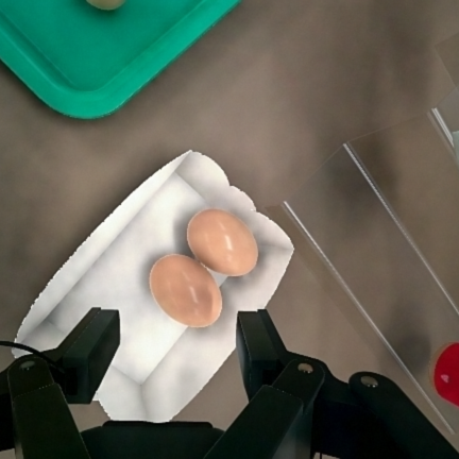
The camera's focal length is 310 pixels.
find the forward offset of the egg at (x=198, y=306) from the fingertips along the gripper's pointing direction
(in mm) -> 29
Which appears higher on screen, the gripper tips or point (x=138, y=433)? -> The gripper tips.
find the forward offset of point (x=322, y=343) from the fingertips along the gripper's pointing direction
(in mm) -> 101
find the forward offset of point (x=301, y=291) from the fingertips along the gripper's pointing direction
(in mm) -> 100
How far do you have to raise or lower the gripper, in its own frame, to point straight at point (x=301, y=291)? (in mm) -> down by 20
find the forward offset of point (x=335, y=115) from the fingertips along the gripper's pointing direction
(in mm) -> 123
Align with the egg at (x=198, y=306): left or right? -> right
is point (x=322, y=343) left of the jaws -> No.
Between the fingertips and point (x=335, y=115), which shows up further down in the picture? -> The fingertips.
